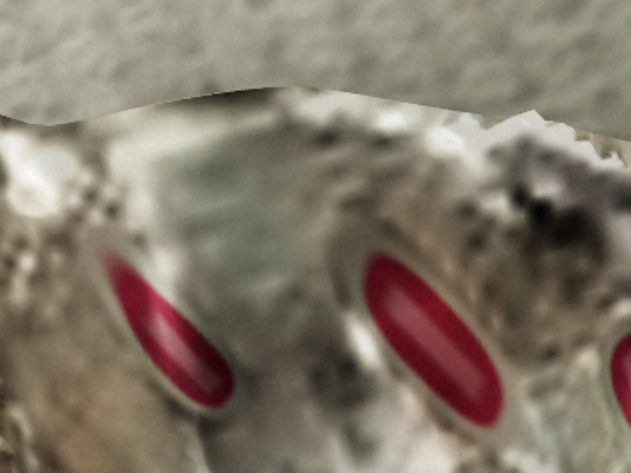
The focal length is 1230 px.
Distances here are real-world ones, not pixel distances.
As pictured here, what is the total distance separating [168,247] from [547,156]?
0.040 meters

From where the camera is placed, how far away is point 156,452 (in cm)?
12.9

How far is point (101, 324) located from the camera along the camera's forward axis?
0.128 meters

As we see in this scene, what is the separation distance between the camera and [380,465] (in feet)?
0.431

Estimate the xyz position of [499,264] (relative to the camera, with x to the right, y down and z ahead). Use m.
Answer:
(0.019, 0.003, 0.130)

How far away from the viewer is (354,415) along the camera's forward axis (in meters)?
0.130

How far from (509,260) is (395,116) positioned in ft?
0.064

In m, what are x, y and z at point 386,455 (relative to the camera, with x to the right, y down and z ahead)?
(0.008, 0.023, 0.131)

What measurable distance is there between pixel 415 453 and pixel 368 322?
15mm

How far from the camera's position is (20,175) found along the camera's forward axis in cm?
13.1

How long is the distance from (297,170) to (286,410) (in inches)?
0.99

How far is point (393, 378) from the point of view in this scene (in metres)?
0.130

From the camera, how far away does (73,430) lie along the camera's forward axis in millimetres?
131

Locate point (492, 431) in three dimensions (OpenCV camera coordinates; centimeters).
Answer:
(1.9, 2.1, 13.2)

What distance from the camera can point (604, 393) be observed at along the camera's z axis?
13.9cm

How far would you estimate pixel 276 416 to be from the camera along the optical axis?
129 mm
